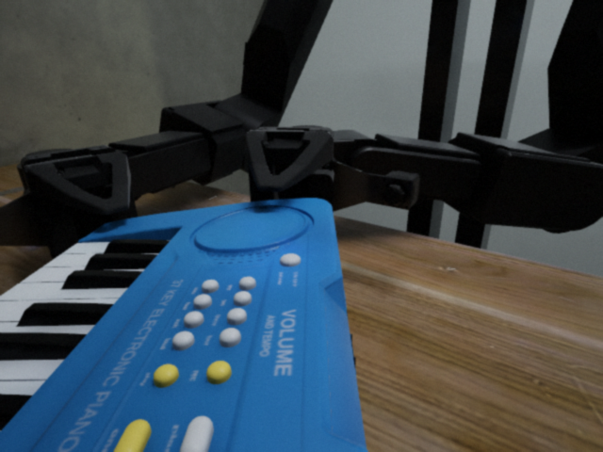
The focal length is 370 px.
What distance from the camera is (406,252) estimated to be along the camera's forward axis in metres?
0.390

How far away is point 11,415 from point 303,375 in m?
0.083

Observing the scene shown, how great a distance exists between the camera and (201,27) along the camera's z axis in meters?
1.115

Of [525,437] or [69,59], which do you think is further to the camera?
[69,59]

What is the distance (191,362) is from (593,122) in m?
0.510

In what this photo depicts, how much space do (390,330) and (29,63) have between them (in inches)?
36.63

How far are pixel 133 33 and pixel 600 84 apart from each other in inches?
39.41

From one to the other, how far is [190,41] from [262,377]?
1199 millimetres

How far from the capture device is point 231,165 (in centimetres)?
55.9

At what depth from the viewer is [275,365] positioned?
0.103 m

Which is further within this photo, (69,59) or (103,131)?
(103,131)

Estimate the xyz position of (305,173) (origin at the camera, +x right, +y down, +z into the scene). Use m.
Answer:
(0.003, -0.035, 0.245)

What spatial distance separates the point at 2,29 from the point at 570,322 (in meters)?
1.041

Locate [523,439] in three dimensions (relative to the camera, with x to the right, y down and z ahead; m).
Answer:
(0.117, 0.113, 0.195)

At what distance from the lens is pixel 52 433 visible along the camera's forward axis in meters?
0.090

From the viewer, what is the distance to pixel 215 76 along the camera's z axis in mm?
1194

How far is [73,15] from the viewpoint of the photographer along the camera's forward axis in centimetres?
83.8

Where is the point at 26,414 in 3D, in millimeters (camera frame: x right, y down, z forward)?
(-72, 50, 97)

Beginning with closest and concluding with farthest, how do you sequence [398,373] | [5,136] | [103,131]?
[398,373] < [5,136] < [103,131]

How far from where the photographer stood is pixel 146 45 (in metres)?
0.989

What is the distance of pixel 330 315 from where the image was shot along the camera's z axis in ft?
0.434

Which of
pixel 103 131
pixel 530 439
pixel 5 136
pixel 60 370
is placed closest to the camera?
pixel 60 370
